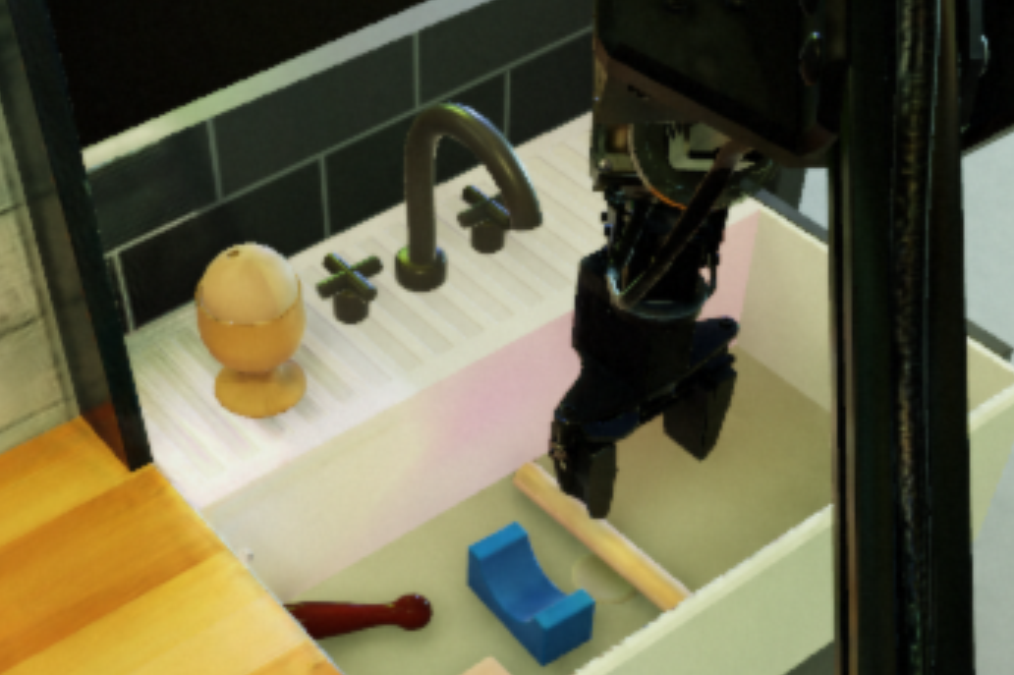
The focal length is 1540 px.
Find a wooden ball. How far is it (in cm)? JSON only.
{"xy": [231, 281], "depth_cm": 64.7}
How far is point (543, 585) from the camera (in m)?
0.72
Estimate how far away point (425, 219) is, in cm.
72.2
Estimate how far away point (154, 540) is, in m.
0.65
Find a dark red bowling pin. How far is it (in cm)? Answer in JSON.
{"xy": [331, 620], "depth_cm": 71.3}
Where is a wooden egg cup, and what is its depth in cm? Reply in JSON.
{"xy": [249, 349], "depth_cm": 65.9}
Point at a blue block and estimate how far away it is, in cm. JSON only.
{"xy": [546, 638], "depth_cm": 69.0}
